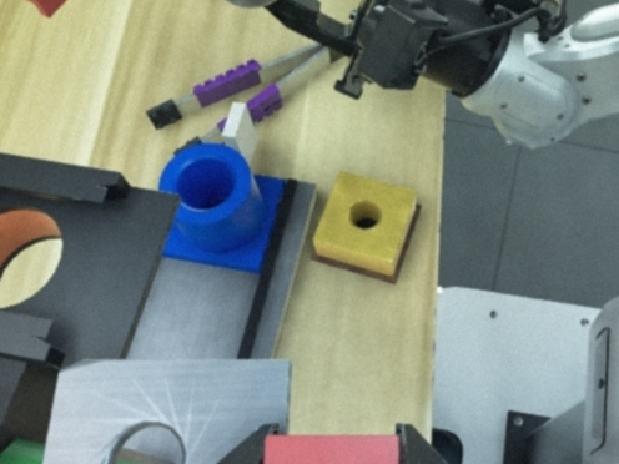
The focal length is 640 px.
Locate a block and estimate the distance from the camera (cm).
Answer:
(348, 221), 37.1 cm

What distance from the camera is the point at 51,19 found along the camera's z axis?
0.498 m

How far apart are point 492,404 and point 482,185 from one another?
1.632 feet

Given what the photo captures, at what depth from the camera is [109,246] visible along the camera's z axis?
0.204 meters

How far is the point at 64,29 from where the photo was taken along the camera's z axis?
493 millimetres

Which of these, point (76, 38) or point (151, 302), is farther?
point (76, 38)

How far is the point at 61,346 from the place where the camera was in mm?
192

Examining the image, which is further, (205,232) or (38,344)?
(205,232)

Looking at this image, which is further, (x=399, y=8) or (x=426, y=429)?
(x=426, y=429)

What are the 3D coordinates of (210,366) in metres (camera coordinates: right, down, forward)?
(-0.022, 0.031, 0.149)

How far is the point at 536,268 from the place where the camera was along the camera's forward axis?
113.5 centimetres

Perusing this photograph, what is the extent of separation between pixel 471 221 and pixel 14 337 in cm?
107.9

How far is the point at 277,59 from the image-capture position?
44.0 centimetres

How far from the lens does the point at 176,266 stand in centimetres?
38.7

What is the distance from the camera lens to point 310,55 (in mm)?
447

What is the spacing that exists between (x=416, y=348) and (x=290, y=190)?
0.399ft

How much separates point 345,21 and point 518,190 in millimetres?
832

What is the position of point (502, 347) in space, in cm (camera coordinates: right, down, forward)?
(27.5, 16.5, 88.7)
